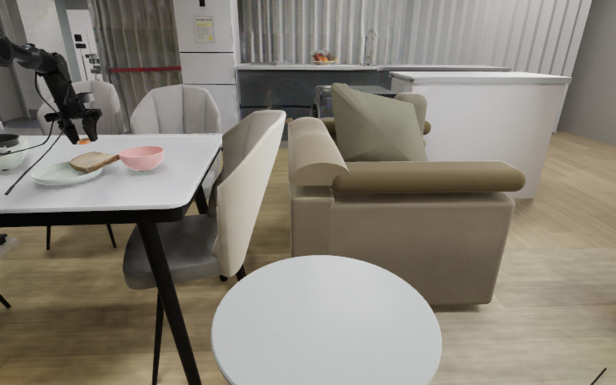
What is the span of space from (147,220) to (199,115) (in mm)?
1225

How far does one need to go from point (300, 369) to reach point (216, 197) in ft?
3.108

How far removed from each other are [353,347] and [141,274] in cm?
72.3

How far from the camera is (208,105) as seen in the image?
1974 millimetres

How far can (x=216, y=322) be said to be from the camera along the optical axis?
715 mm

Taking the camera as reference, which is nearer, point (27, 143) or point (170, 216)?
point (170, 216)

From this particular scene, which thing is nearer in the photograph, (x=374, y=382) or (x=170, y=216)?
(x=374, y=382)

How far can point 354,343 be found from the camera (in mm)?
665

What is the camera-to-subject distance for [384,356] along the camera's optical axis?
63.8 centimetres

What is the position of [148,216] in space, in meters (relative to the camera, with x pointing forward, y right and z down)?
(0.911, -0.408, 0.061)

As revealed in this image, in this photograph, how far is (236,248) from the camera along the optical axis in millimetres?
1130

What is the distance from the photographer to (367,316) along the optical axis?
0.733 m

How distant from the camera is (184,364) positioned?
113.3cm

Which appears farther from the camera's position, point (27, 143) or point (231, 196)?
point (27, 143)

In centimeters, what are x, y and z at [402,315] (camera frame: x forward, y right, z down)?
(73.6, 19.5, 25.5)

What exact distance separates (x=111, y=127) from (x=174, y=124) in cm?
48.8

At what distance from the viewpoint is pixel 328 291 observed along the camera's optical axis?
0.807 metres
